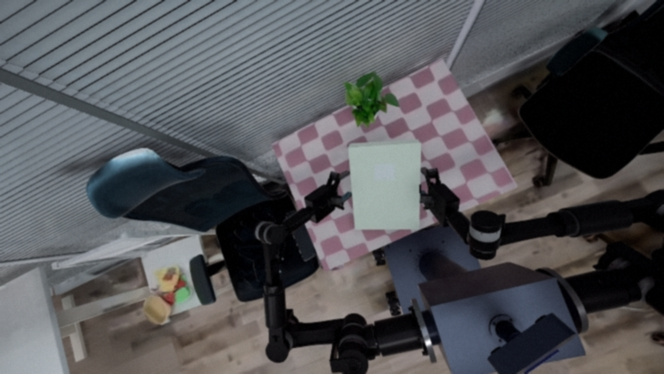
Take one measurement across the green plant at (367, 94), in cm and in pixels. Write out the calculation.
Real span ≈ 15.7 cm
Endpoints: (360, 77), (377, 114)
Span in pixels = √((377 − 360)² + (114 − 77)²) = 41 px
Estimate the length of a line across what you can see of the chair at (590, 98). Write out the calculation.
Real span ≈ 62.2 cm
Endpoints: (565, 45), (623, 167)
Span in pixels = √((623 − 565)² + (167 − 45)²) = 135 px
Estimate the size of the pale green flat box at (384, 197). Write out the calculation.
Real span ≈ 33.0 cm
Endpoints: (384, 141), (384, 229)
Span in pixels = 229 − 141 = 88 px
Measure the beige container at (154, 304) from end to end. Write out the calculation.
Real span ≈ 15.0 cm
Endpoints: (144, 302), (166, 316)
Span in pixels = √((166 − 144)² + (316 − 302)²) = 26 px
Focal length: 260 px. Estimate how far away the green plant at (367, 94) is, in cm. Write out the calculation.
Distance = focal length × real span / span in pixels = 260 × 15.7 / 41 = 99.6 cm
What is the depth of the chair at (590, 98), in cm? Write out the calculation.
Distance = focal length × real span / span in pixels = 260 × 62.2 / 135 = 119.8 cm
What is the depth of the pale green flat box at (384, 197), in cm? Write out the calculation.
Distance = focal length × real span / span in pixels = 260 × 33.0 / 88 = 97.5 cm
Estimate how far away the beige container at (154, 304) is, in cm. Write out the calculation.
Distance = focal length × real span / span in pixels = 260 × 15.0 / 26 = 150.0 cm
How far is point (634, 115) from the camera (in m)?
1.20
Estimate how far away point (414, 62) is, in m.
1.13
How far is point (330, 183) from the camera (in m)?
0.90
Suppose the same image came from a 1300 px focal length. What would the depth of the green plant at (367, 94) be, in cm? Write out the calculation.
Distance = focal length × real span / span in pixels = 1300 × 15.7 / 41 = 497.8 cm
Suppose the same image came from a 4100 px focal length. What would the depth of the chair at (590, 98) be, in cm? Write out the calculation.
Distance = focal length × real span / span in pixels = 4100 × 62.2 / 135 = 1889.0 cm
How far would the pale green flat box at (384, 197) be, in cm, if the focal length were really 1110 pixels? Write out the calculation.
Distance = focal length × real span / span in pixels = 1110 × 33.0 / 88 = 416.2 cm
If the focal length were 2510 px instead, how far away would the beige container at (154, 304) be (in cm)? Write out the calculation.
Distance = focal length × real span / span in pixels = 2510 × 15.0 / 26 = 1448.1 cm
